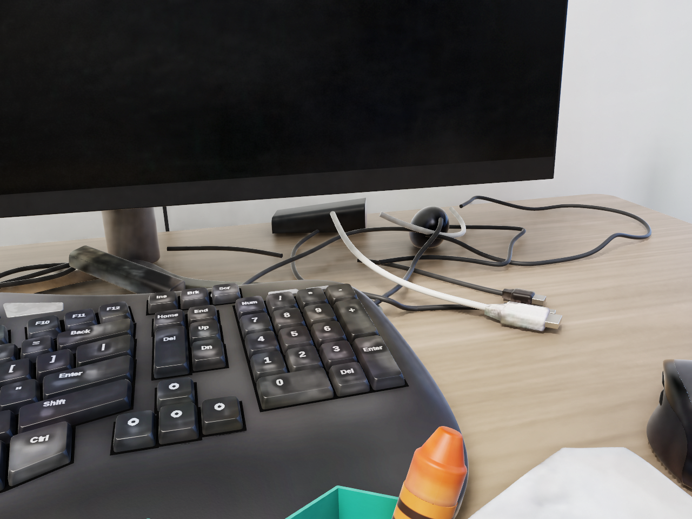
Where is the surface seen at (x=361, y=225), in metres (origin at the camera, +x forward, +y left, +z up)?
(0.676, -0.018, 0.038)

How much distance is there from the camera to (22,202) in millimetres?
417

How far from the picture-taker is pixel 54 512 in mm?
241

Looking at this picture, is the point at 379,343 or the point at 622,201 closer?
the point at 379,343

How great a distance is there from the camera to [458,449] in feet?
0.50

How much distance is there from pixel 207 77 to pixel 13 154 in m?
0.14

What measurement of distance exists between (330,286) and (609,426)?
181 millimetres

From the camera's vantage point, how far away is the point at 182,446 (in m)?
0.27

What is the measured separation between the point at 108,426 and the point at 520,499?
0.619ft

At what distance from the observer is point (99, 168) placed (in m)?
0.42

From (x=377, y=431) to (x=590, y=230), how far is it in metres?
0.48

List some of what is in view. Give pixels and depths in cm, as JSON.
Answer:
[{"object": "black cables", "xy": [460, 259], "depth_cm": 57.2}, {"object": "orange crayon", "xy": [432, 478], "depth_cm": 14.8}, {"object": "white cable", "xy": [534, 313], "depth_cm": 44.2}]

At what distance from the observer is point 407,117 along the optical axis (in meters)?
0.45

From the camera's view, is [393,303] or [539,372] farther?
[393,303]

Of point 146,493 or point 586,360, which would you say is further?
point 586,360

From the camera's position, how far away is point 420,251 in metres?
0.57

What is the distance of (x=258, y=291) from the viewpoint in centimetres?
39.5

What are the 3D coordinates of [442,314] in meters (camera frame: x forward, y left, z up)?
(0.477, -0.076, -0.043)
